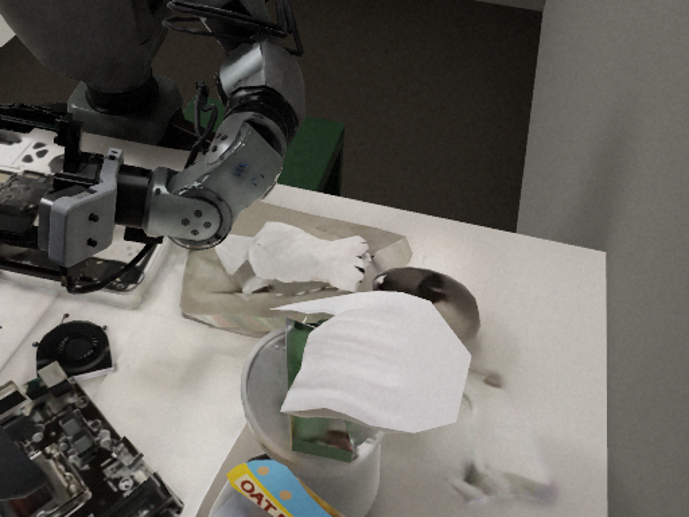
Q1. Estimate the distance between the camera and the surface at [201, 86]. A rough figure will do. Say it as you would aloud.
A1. sixty-five centimetres

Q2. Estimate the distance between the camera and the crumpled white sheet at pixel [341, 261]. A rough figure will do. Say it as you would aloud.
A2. sixty-seven centimetres

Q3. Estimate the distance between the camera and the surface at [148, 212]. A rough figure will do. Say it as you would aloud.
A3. fifty-five centimetres

